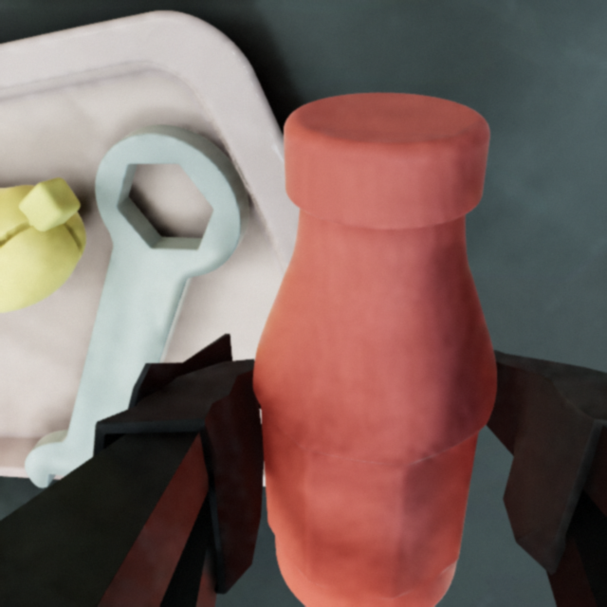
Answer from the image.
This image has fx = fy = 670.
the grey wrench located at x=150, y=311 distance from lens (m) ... 0.19
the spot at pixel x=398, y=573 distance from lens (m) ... 0.09
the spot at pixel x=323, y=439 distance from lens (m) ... 0.08
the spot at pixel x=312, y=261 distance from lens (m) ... 0.07
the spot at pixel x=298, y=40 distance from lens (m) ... 0.14
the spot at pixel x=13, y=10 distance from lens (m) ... 0.16
